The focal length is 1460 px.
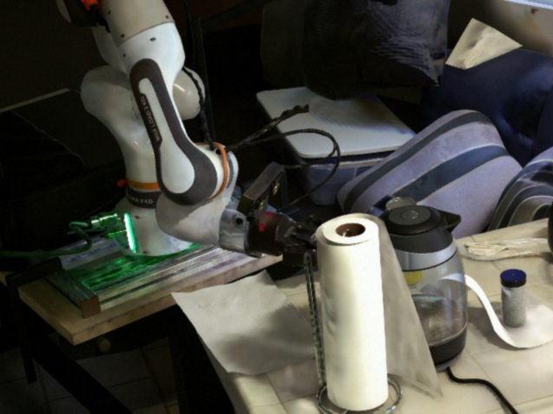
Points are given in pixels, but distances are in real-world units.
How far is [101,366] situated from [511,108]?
4.466 ft

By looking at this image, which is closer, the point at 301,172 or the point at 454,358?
the point at 454,358

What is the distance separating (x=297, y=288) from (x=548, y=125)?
1186 mm

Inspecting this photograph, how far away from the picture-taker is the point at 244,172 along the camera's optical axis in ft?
13.57

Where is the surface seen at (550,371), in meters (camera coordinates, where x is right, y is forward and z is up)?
(0.415, 2.216, -0.249)

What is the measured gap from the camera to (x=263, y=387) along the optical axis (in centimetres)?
225.3

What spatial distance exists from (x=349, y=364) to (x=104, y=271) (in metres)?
1.00

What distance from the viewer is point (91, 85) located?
9.522 ft

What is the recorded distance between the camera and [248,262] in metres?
3.06

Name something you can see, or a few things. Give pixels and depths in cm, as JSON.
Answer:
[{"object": "spice shaker", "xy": [514, 301], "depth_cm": 230.8}, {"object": "white paper towel roll", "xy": [356, 369], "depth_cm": 212.4}, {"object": "metal paper towel holder", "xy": [320, 374], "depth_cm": 221.5}, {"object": "white tissue", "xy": [536, 325], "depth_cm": 233.4}, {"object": "clear plastic packet", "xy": [498, 247], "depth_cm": 255.6}]

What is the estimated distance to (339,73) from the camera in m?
3.96

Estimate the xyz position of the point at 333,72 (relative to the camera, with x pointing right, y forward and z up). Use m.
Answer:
(0.154, 3.974, 0.367)

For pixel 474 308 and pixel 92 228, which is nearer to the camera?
pixel 474 308

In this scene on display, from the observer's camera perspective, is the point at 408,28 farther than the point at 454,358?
Yes

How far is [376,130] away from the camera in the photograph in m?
3.88

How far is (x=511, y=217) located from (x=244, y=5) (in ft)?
2.59

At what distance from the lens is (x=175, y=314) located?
9.873 feet

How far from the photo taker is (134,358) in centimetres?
414.5
